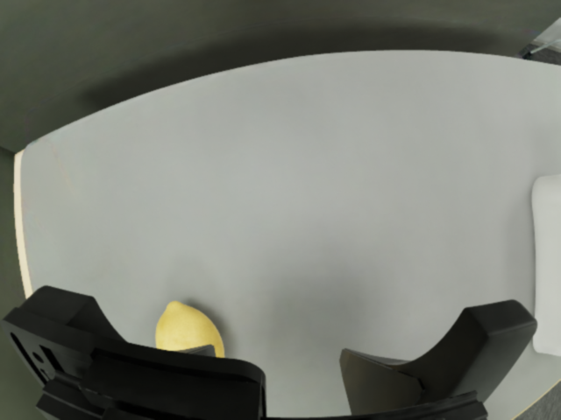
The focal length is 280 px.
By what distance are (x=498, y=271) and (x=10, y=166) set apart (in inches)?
43.85

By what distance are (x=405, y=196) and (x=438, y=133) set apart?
0.096m

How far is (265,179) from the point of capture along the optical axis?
276 mm

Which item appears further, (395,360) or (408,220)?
(408,220)

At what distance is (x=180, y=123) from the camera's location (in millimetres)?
281

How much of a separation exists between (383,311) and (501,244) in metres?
0.186

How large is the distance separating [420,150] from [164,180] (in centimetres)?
28.5

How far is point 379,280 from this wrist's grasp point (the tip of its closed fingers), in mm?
160

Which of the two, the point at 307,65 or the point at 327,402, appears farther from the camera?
the point at 307,65

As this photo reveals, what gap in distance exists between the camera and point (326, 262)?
268mm

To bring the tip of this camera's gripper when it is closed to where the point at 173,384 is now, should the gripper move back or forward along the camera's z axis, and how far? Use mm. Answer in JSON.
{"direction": "back", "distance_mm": 112}

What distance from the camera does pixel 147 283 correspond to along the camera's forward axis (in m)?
0.263

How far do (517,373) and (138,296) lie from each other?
1.749ft

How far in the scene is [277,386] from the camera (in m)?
0.253

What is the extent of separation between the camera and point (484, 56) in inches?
11.93

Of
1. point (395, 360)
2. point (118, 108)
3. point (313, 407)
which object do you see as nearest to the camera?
point (395, 360)

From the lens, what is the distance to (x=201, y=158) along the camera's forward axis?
0.277 meters

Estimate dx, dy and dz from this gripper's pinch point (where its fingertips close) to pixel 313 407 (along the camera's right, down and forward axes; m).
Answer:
(0.038, 0.135, 0.105)

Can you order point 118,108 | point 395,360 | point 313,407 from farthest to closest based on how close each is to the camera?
1. point 118,108
2. point 313,407
3. point 395,360

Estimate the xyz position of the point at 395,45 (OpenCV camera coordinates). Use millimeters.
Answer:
(291, -415, 571)

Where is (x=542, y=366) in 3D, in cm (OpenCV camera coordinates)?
(43.1, 25.8, 25.4)

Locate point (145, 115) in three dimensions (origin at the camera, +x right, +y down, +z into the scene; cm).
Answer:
(-15.6, -11.0, 28.2)

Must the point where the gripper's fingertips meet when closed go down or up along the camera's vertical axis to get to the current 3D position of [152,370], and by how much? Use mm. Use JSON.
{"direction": "up", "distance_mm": 59}

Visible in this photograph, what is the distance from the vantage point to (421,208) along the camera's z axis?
0.276 meters

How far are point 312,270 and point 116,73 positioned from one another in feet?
1.730

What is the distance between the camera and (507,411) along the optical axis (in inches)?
9.68

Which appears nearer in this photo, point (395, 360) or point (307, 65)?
point (395, 360)
